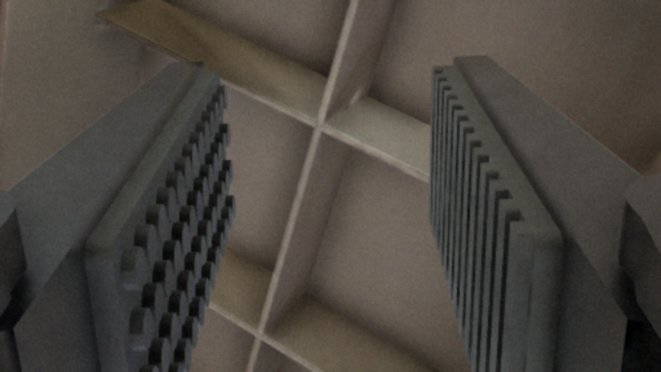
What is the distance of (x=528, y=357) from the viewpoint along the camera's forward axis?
0.06 meters

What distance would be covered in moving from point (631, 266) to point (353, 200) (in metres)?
0.20

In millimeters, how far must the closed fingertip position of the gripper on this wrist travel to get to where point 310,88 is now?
124

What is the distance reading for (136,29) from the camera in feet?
0.76

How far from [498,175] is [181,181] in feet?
0.10

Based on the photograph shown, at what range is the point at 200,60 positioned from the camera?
22.4cm

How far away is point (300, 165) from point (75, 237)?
7.87 inches

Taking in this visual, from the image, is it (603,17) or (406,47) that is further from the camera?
(406,47)

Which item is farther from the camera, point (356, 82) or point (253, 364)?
point (253, 364)

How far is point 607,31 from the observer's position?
0.20 metres

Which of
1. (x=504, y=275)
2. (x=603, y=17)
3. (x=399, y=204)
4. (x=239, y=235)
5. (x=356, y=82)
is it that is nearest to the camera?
(x=504, y=275)

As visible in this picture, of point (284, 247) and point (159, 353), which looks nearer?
point (159, 353)

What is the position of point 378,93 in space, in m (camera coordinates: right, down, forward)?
(0.014, -0.027, 0.231)

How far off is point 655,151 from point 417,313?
0.296 ft

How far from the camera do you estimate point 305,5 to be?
232mm

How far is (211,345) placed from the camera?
0.30 m

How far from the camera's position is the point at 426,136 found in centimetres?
22.0

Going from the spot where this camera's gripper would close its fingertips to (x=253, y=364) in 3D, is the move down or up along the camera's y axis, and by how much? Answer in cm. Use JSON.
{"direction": "down", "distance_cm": 6.3}

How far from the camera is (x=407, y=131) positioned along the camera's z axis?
0.22 m

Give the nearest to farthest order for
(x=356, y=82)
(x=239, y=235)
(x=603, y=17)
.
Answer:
(x=603, y=17)
(x=356, y=82)
(x=239, y=235)

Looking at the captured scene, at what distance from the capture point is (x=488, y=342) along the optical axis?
67 millimetres

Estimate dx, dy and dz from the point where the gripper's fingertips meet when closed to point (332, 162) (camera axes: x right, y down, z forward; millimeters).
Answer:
(1, -2, 126)

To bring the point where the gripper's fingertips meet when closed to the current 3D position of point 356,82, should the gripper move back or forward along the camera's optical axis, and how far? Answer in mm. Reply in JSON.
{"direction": "forward", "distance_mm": 113}

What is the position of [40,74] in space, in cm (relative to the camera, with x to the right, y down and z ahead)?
(-8.2, -3.2, 22.4)

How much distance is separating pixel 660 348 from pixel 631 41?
16.9 centimetres

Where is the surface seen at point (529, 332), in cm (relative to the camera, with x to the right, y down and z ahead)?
(1.4, 1.0, 5.6)

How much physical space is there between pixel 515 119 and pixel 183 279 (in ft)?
0.12
